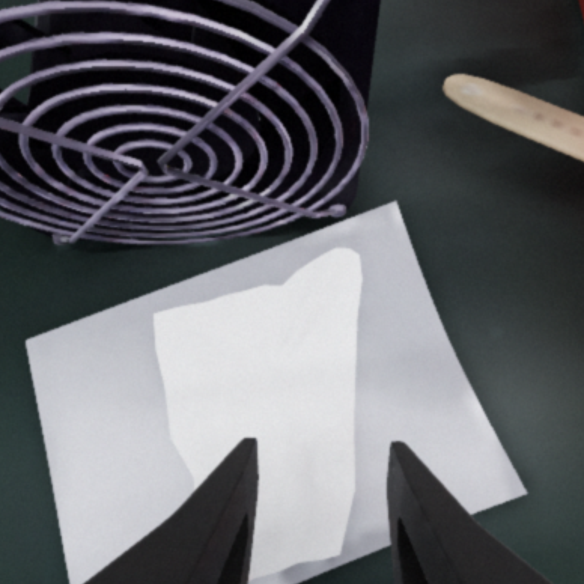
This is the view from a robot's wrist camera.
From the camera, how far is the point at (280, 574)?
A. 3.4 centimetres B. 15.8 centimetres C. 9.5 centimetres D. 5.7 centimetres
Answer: B. 15.8 centimetres
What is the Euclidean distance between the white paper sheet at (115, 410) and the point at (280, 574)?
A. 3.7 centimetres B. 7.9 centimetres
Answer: B. 7.9 centimetres
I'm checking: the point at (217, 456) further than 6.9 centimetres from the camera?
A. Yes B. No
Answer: A. Yes
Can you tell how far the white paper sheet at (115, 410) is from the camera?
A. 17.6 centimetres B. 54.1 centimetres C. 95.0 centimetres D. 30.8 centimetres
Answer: A. 17.6 centimetres
